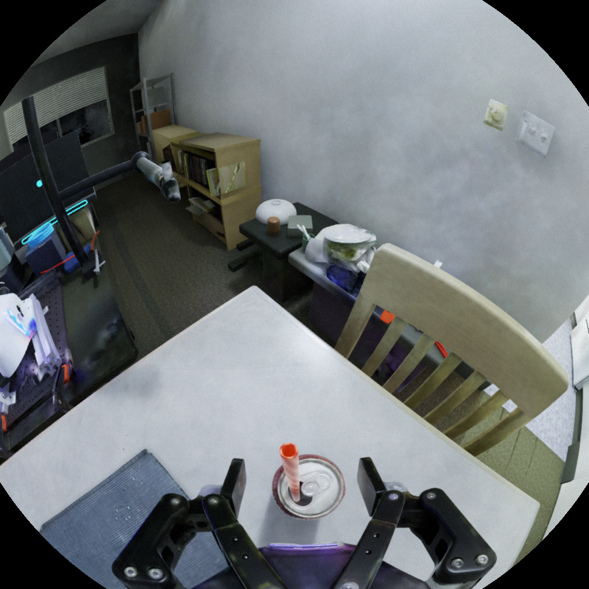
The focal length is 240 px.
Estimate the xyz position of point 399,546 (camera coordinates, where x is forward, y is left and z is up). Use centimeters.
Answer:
(16.8, -13.8, -33.1)

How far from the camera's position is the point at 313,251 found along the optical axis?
97.8 centimetres

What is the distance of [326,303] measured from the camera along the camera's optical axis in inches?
44.62

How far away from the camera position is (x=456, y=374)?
1.121 meters

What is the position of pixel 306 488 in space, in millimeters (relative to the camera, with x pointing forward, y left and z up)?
(154, -10, -161)

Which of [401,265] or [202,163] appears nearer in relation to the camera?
[401,265]

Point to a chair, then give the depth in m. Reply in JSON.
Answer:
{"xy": [442, 305], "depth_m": 0.322}

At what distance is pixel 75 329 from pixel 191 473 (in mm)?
426

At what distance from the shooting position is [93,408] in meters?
0.269

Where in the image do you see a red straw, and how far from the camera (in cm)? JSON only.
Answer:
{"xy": [292, 475], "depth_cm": 11.1}

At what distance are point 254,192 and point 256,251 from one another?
42.7 centimetres

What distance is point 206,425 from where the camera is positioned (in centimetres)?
28.7

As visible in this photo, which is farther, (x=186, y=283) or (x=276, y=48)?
(x=186, y=283)

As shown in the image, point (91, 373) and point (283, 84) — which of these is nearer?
point (91, 373)

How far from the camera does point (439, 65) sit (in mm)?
469

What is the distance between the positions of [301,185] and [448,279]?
4.044ft

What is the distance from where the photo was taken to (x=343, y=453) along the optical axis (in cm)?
27.1

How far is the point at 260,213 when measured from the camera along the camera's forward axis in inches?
47.12

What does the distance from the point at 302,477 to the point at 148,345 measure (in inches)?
51.70
